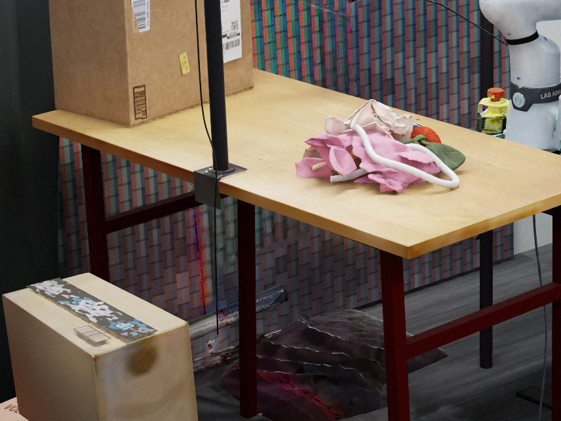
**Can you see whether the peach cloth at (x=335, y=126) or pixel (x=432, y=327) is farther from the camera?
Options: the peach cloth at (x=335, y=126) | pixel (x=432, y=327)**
pixel (x=432, y=327)

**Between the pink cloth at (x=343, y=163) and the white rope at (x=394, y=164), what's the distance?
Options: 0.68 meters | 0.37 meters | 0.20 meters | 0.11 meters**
0.11 meters

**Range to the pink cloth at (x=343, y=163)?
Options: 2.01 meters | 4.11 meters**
4.11 meters

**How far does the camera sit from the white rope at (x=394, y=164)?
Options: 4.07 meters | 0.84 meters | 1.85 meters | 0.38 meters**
4.07 meters

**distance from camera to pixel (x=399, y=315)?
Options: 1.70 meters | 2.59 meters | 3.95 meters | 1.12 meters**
3.95 meters

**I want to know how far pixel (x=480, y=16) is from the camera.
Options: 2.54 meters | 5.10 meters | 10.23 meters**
5.10 meters

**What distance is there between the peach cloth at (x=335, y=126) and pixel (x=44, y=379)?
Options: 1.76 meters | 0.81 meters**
0.81 meters

